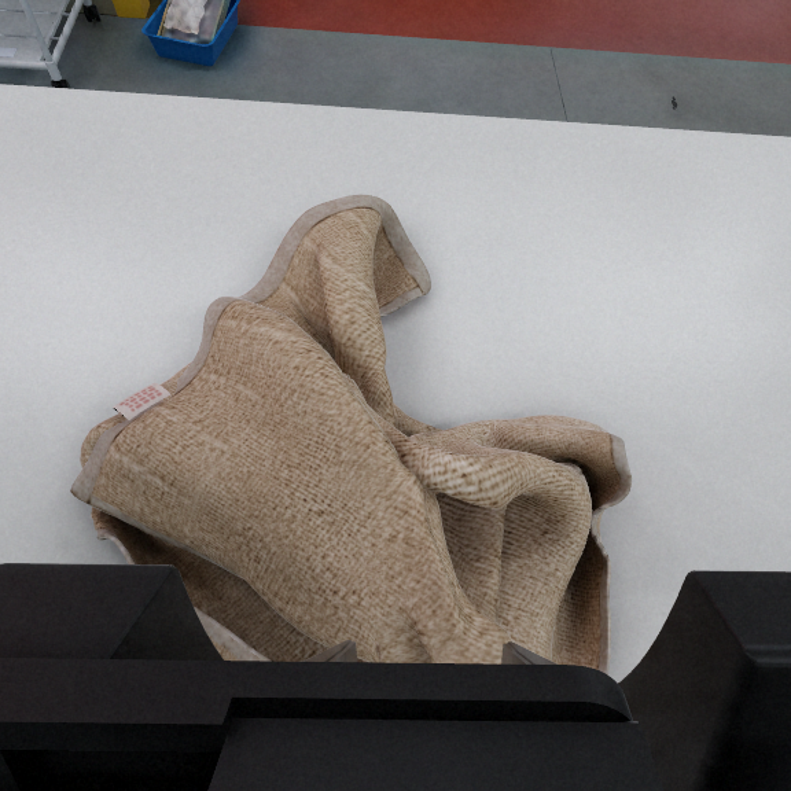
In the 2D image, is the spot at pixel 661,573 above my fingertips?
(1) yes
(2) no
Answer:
(1) yes
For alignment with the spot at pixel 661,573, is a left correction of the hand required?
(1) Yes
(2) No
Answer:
(2) No
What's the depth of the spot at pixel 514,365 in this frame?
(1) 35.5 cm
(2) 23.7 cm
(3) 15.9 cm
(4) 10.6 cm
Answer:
(1) 35.5 cm
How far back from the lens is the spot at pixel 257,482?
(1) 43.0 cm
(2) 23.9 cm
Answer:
(2) 23.9 cm
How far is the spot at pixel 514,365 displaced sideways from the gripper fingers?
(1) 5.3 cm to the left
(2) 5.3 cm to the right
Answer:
(2) 5.3 cm to the right
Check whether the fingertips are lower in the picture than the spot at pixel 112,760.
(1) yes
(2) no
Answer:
(2) no
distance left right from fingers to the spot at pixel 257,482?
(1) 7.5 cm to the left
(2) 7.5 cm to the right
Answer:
(1) 7.5 cm to the left
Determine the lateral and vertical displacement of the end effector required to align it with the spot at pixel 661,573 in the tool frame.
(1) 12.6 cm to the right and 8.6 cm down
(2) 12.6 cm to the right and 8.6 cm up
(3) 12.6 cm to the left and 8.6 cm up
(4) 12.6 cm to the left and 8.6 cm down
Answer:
(1) 12.6 cm to the right and 8.6 cm down
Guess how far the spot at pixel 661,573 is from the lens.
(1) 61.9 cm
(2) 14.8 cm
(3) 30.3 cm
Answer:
(3) 30.3 cm
